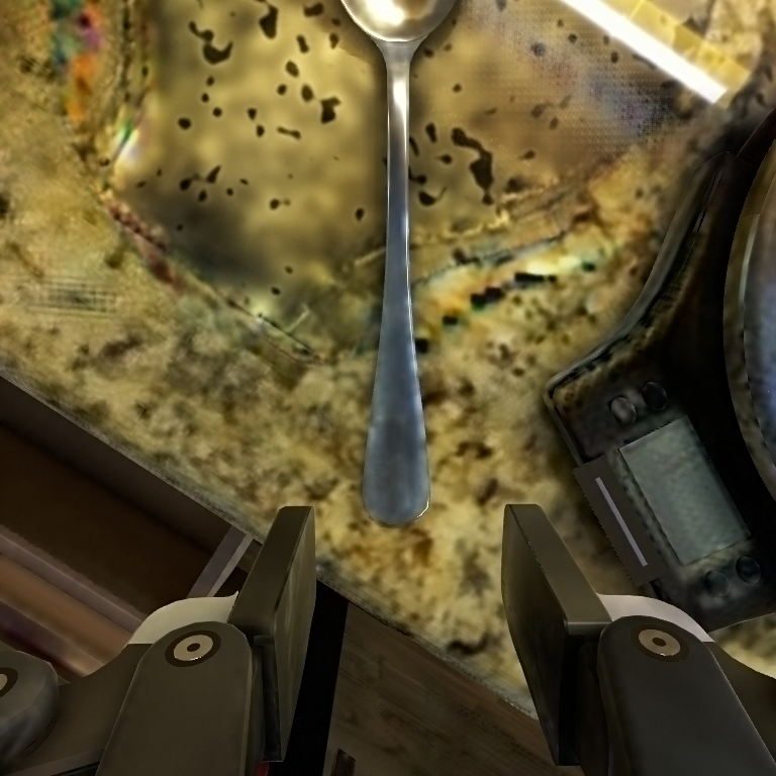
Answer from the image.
Which way should I jog the tool to line it up with the point at (143, 15), left or right? left
how far to the point at (84, 625) from gripper tips in each direction
(Unit: millimeters) Digits only. Use signs: + is left and up and forward. 147, -100, 112
How big is the gap between the gripper tips and the silver spoon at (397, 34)? (Unit: millimeters) Digits only. 142
How far does the camera sit from the point at (143, 15)? (Unit: millimeters) Digits only. 146
How far to the left or right of where the gripper is pointing is the point at (348, 216)? (Unit: millimeters) Digits only. Count left as positive. 16
In the wrist-mounted camera's picture, how far above or below the tool's aim does the point at (348, 216) appear? (Unit: millimeters) Digits only. Count up as positive. 76
Quick one: depth of the point at (348, 216)? (Unit: millimeters) Digits only. 148
